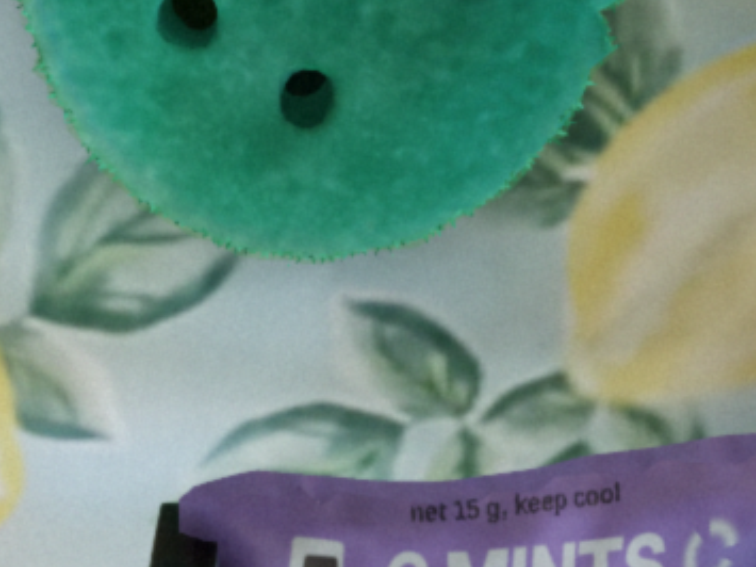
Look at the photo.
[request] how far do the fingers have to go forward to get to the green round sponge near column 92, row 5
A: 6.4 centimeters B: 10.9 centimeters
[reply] A
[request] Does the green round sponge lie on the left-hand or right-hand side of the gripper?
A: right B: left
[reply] B
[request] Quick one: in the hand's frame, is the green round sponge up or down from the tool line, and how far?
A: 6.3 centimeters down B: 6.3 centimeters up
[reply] B
